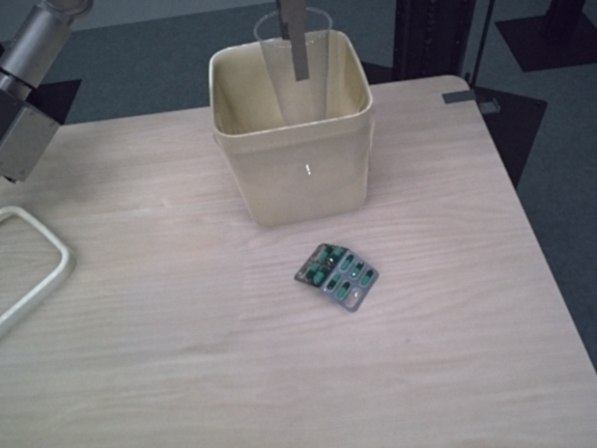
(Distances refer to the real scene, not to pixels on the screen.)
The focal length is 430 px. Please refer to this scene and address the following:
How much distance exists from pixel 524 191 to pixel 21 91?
4.029 ft

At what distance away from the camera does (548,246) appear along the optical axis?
3.734 feet

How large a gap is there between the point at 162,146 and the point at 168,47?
60.88 inches

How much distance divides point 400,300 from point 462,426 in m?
0.125

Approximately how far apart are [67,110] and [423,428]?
72.57 inches

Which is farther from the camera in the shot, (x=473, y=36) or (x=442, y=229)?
(x=473, y=36)

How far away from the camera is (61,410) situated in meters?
0.420

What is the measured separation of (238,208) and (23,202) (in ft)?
1.002

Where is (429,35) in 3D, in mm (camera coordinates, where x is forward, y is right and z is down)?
(842, 255, -365)

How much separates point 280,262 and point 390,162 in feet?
0.641

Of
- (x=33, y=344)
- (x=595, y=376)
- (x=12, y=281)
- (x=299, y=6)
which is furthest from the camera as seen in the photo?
(x=12, y=281)

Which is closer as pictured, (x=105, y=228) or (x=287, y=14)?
(x=287, y=14)

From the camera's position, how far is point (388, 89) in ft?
2.091

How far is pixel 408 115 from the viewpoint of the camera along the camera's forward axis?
60.0 cm

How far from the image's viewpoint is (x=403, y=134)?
1.902 ft

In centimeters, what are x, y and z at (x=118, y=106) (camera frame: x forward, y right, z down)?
(174.2, -71.8, -47.0)

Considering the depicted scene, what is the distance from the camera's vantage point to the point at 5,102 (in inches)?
18.50

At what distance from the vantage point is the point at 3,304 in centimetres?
50.0

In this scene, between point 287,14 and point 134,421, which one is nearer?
point 287,14

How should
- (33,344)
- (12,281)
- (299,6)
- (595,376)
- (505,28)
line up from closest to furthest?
(299,6) → (595,376) → (33,344) → (12,281) → (505,28)

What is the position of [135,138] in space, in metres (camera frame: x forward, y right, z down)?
(0.644, -0.241, -0.126)

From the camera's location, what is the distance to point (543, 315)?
0.414 meters

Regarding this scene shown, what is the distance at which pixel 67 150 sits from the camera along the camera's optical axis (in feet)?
2.123
